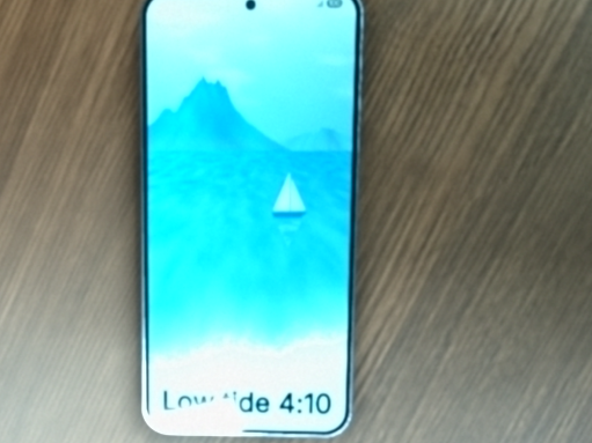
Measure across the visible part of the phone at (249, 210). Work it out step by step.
True span ≈ 7.1 cm
Edge pixels: (141, 210), (357, 210)
Span in the image = 357 - 141 = 216 px
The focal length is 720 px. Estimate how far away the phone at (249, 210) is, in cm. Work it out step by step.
Depth = focal length * true span / span in the image = 720 * 7.1 / 216 = 23.7 cm
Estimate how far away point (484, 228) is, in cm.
24.2
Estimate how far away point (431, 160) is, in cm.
24.0
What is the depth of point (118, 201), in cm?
24.4
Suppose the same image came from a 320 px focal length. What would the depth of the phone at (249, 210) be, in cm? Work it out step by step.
Depth = focal length * true span / span in the image = 320 * 7.1 / 216 = 10.5 cm
